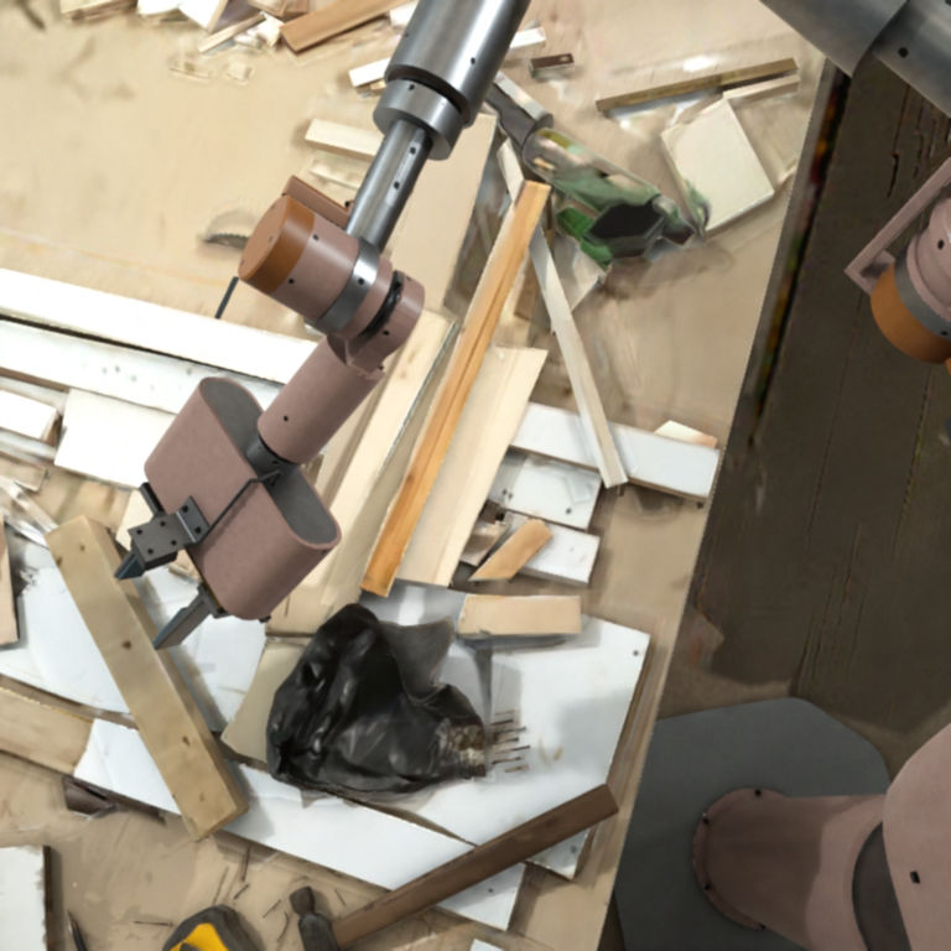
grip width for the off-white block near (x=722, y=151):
9.6 centimeters
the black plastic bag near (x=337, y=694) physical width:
18.3 centimeters
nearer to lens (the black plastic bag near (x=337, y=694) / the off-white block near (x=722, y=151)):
the black plastic bag
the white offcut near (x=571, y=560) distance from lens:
96.1 centimeters
